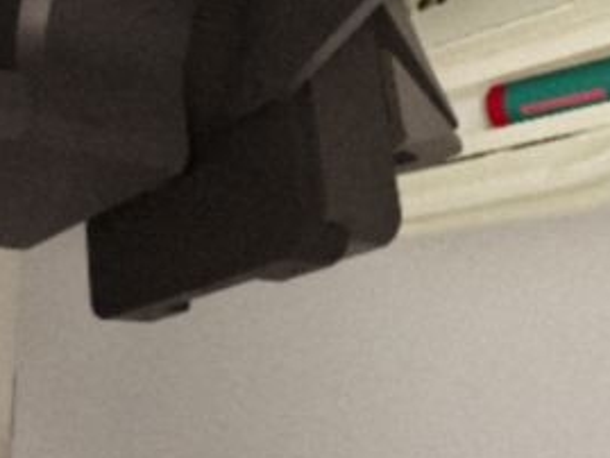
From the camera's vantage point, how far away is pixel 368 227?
162mm

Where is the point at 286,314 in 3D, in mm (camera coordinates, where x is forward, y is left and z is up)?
(357, 8, -35)

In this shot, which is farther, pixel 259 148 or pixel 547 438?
pixel 547 438

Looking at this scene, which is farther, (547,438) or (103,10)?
(547,438)

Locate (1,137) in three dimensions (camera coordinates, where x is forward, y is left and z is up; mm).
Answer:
(116, 42, 13)

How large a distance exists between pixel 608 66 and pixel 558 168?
0.098ft

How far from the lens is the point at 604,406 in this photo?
10.61 inches

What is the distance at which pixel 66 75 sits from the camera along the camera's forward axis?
0.404 ft

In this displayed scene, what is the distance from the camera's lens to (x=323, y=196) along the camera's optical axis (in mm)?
153

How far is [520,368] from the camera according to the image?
11.34 inches

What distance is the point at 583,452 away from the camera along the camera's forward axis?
272 millimetres

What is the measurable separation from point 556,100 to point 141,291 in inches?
5.52

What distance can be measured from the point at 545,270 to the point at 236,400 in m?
0.148

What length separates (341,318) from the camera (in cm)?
33.8

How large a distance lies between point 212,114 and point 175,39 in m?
0.023

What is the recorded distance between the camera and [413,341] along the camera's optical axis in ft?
1.036
